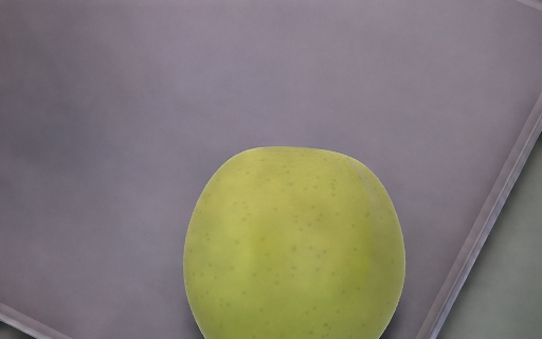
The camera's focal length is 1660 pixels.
(1) Give an estimate of the distance between the spot at pixel (202,298) and the pale yellow pear at pixel (240,272). (in metres) Reply in plain English.
Solution: The real-world distance between the spot at pixel (202,298) and the pale yellow pear at pixel (240,272) is approximately 0.020 m.
(2) How far from the camera would you say the pale yellow pear at pixel (240,272) is, in metres? Reply in plain English.
Solution: From the viewpoint of this photo, the pale yellow pear at pixel (240,272) is 0.539 m away.
(3) Which is farther from the spot the photo was taken from, the spot at pixel (368,84) or the spot at pixel (254,316)? Reply in plain English.
Solution: Between the spot at pixel (368,84) and the spot at pixel (254,316), the greater distance from the camera belongs to the spot at pixel (368,84).
